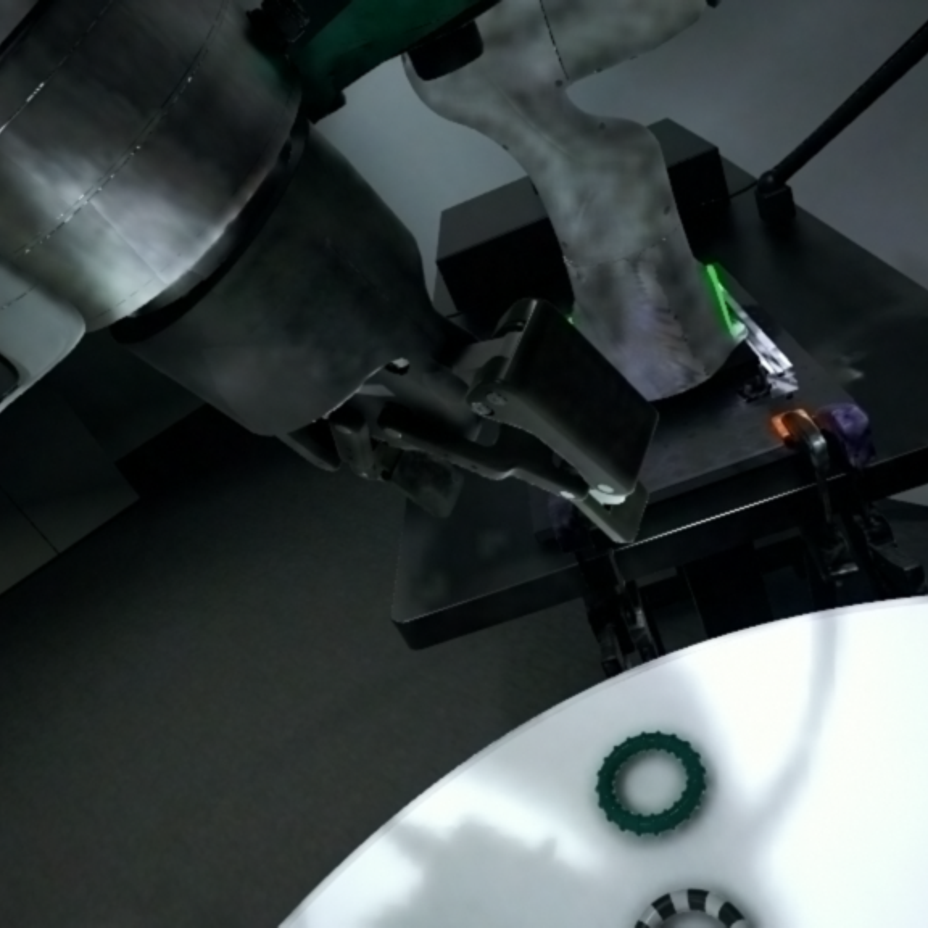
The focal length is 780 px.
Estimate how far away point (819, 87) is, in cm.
157.6
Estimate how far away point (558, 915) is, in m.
0.41
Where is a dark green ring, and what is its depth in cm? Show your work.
Pixel: (653, 825)
Edge pixels: (598, 783), (705, 783)
Apparent size = 705 - 598 = 107 px
Real size ~ 6.1 cm
Distance from the camera = focal length * real size / apparent size = 780 * 6.1 / 107 = 44.5 cm
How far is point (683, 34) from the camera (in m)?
1.70
